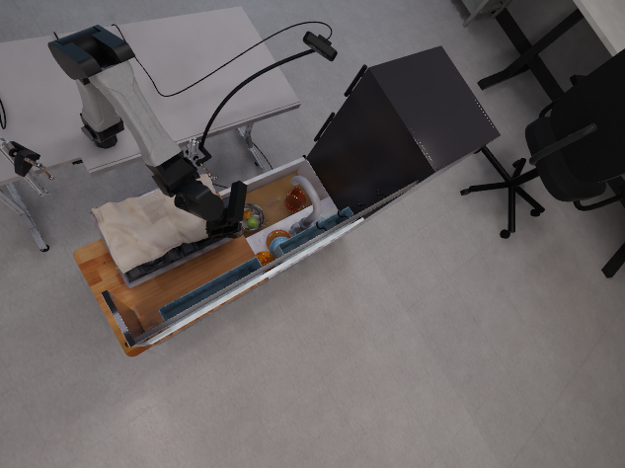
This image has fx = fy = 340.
- distance between the spot at (532, 395) and the reddish-orange translucent pot at (295, 204): 1.7 meters
- the spot at (161, 419) distance to camera: 1.3 meters
- range offset the spot at (451, 243) behind the reddish-orange translucent pot at (295, 204): 0.8 meters
- distance the faucet spout at (308, 185) to the spot at (241, 21): 0.7 meters
- front-most of the faucet spout at (308, 185), the spot at (241, 21): the faucet spout at (308, 185)
- the spot at (532, 395) depth: 1.9 meters
- the spot at (49, 6) observed depth: 1.6 meters
